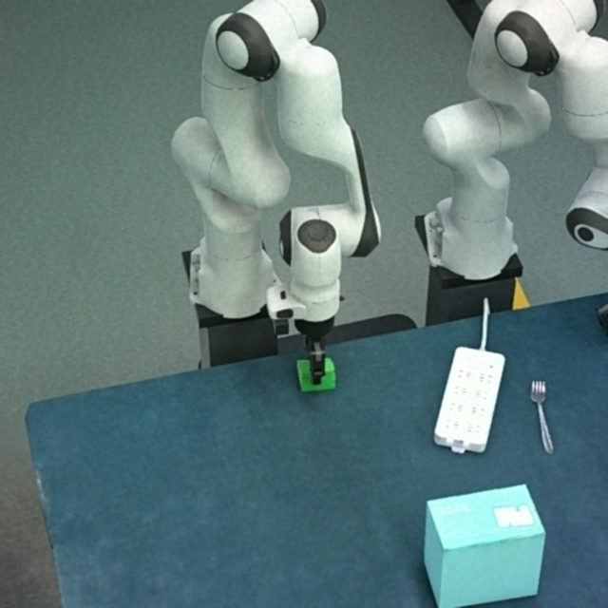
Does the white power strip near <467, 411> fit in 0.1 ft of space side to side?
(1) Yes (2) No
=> 2
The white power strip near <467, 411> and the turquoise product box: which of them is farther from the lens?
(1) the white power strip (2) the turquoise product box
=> 1
